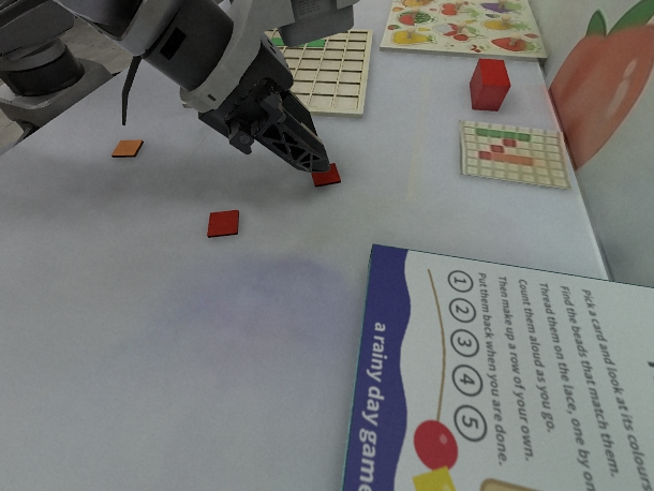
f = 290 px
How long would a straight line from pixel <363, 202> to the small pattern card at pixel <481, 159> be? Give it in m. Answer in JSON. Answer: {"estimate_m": 0.125}
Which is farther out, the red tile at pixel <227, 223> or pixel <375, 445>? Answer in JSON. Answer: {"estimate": "red tile at pixel <227, 223>"}
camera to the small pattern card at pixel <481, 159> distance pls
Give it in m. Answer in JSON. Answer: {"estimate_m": 0.273}
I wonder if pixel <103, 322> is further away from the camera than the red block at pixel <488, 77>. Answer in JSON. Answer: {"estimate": false}
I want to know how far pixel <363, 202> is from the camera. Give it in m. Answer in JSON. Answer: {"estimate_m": 0.251}
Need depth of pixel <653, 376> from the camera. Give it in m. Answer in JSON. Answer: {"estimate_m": 0.144}
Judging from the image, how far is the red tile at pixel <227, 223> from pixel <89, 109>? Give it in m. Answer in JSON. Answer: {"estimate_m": 0.275}
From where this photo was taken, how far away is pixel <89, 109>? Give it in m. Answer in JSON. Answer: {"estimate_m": 0.338}
